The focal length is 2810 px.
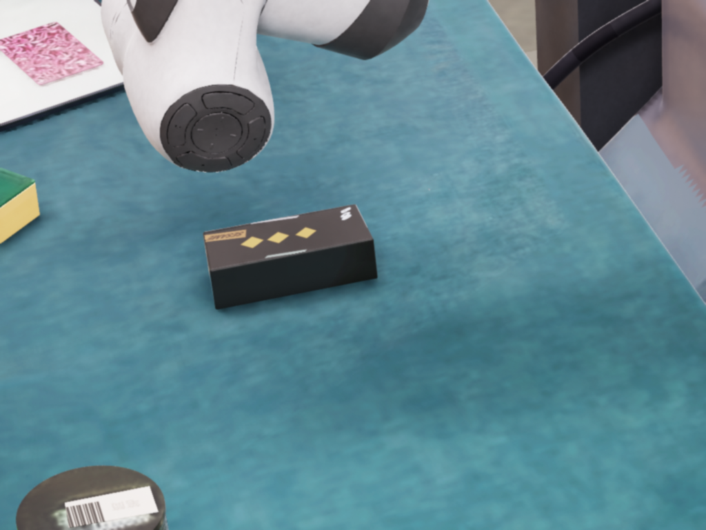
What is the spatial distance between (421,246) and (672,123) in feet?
1.479

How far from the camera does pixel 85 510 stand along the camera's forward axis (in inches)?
61.57

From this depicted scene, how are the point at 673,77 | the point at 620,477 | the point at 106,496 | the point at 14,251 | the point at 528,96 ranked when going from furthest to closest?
the point at 673,77 → the point at 528,96 → the point at 14,251 → the point at 620,477 → the point at 106,496

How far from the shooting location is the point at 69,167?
2.070m

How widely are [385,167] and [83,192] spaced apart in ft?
0.719

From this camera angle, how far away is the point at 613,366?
181.1cm

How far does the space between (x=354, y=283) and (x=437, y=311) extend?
0.068 meters

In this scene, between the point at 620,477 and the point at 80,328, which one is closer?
the point at 620,477

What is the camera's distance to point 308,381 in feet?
5.970

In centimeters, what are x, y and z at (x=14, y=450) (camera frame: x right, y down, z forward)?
(-21.4, 11.7, 177.8)

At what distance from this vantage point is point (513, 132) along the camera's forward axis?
2069mm

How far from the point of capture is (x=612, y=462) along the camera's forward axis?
5.662 ft

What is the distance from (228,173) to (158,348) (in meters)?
0.224

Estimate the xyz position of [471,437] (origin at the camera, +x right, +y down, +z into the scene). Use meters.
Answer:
(0.074, 0.107, 1.758)

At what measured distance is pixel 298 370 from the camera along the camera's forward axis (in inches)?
72.11

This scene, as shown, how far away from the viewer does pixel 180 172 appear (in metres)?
2.053

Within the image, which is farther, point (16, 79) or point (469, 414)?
point (16, 79)
